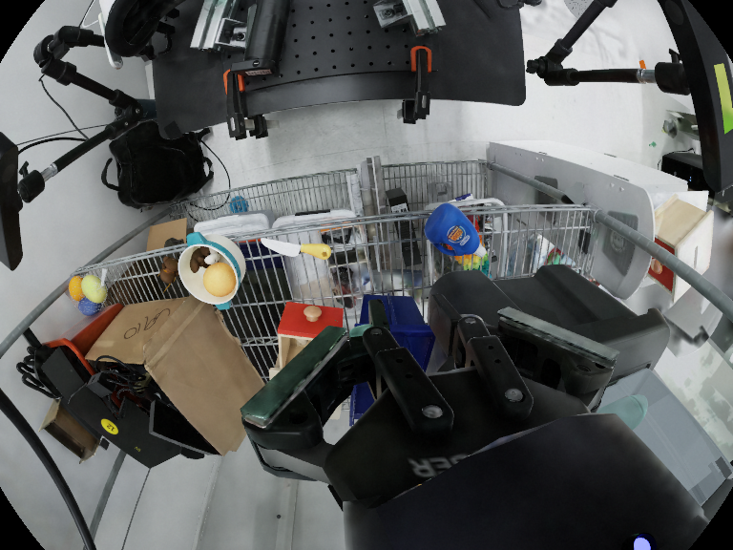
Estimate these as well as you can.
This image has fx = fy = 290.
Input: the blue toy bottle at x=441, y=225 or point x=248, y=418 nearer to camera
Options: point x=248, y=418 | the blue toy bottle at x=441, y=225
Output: point x=248, y=418
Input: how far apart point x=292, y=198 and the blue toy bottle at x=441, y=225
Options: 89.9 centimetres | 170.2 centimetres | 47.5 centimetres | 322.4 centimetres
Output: 89.9 centimetres
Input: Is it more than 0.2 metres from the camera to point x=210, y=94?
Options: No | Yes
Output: Yes
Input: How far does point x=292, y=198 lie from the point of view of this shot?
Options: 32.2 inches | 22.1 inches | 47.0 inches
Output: 47.0 inches
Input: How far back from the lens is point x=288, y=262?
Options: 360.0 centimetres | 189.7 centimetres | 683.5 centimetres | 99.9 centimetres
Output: 99.9 centimetres
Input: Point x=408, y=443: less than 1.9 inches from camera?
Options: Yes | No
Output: No
